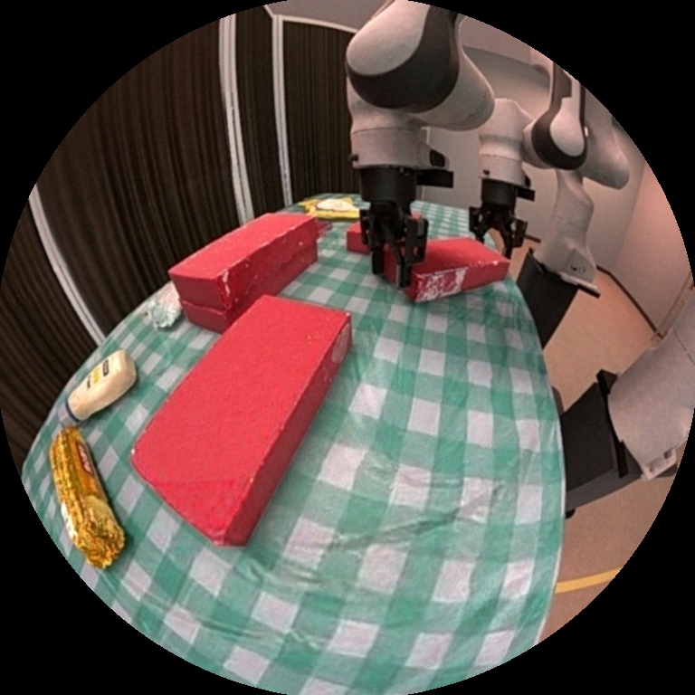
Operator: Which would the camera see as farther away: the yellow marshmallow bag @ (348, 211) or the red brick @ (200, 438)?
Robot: The yellow marshmallow bag.
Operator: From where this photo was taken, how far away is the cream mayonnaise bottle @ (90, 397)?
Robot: 0.179 m.
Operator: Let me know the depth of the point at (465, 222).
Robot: 0.688 m.
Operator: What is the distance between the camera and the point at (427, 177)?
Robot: 0.260 m.
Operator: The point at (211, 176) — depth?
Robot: 0.485 m.
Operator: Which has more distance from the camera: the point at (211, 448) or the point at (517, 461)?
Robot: The point at (517, 461).
